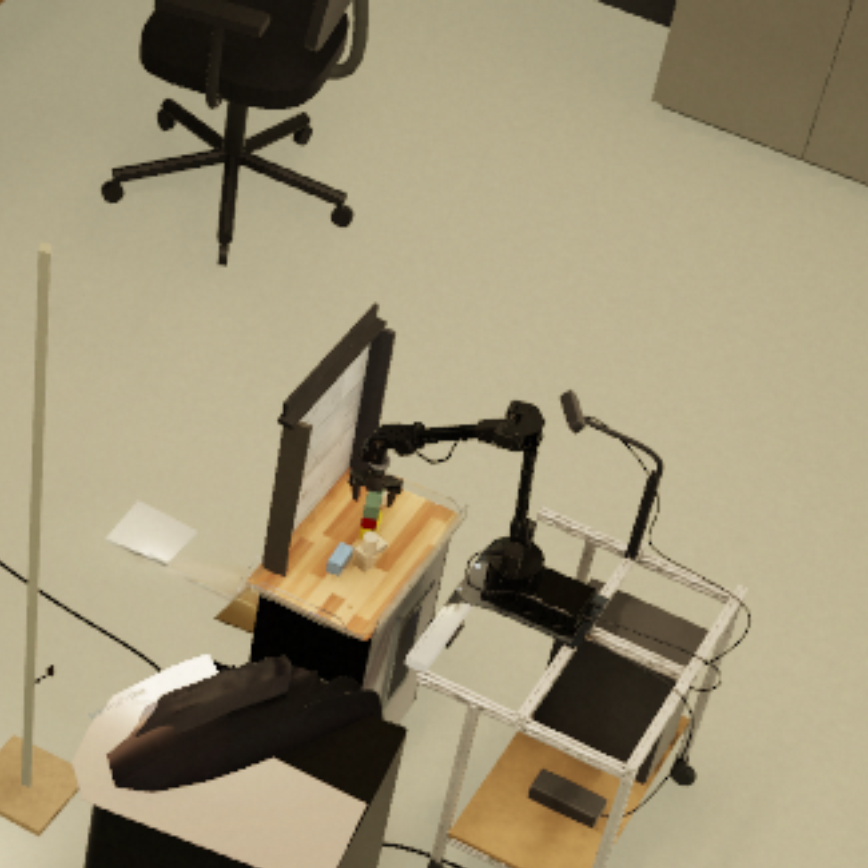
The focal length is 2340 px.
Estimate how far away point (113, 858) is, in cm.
404.3
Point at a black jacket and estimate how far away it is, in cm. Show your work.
Location: (281, 698)
Opposite edges: (109, 764), (346, 677)
Apparent span = √((346 − 109)² + (764 − 677)²) = 252 px
Real span ≈ 46.5 cm
Distance = focal length × real span / apparent span = 2340 × 46.5 / 252 = 431.8 cm
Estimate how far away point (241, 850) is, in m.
3.91
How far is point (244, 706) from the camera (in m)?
4.08
